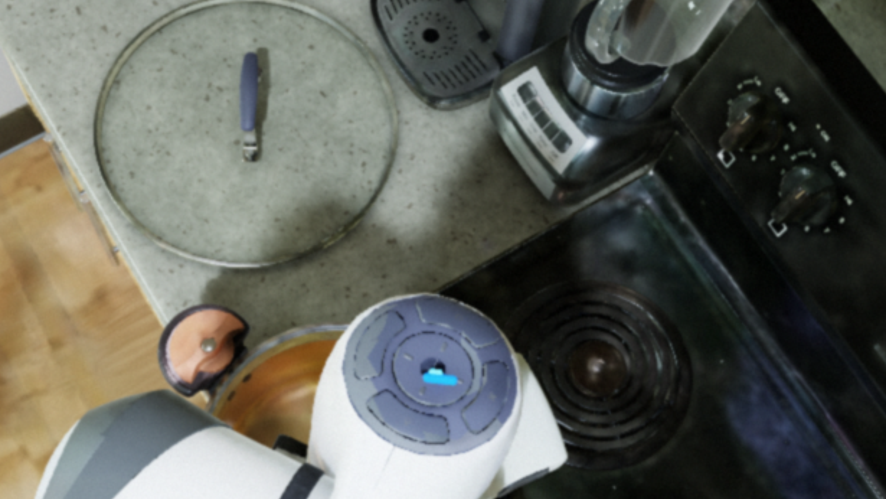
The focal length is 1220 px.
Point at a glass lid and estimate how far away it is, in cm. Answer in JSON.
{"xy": [265, 183], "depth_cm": 121.8}
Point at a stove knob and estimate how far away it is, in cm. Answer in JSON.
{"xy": [751, 111], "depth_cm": 95.4}
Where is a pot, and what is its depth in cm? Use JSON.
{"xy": [200, 362], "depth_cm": 97.2}
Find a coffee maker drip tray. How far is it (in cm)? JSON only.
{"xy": [411, 18], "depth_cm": 128.2}
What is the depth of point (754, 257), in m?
1.114
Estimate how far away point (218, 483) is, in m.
0.481
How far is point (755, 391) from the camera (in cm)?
115.5
